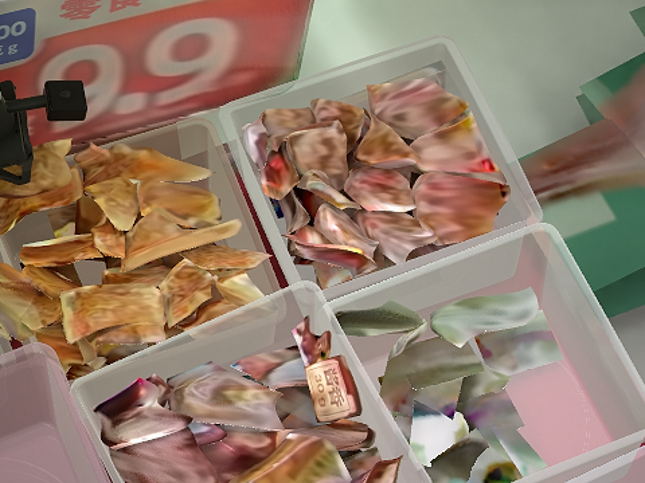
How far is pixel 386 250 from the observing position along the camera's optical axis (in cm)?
253.2

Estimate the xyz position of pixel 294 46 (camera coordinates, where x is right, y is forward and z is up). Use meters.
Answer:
(-0.033, 2.641, 0.236)

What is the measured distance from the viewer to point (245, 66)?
8.631 feet

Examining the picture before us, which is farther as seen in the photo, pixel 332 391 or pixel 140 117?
pixel 140 117

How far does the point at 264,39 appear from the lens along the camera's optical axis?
8.541 feet

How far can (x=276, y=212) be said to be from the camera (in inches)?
105.04

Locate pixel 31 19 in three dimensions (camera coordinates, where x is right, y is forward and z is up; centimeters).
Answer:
(-31.8, 239.3, 24.3)

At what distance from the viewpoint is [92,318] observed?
2.437 metres

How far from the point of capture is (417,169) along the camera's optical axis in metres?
2.607

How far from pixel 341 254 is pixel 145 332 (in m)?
0.245

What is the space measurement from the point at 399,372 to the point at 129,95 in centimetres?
45.5

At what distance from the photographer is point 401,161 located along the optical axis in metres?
2.582

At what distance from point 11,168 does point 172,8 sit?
0.842 ft

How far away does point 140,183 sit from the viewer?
255.1cm

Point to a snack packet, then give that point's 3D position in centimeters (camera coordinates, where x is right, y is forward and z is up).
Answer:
[312,177], at (-1.2, 255.8, 7.5)

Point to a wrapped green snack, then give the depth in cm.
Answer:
(496, 313), 253.0 cm

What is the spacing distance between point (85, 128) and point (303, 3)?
0.297 meters

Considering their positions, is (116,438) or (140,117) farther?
(140,117)
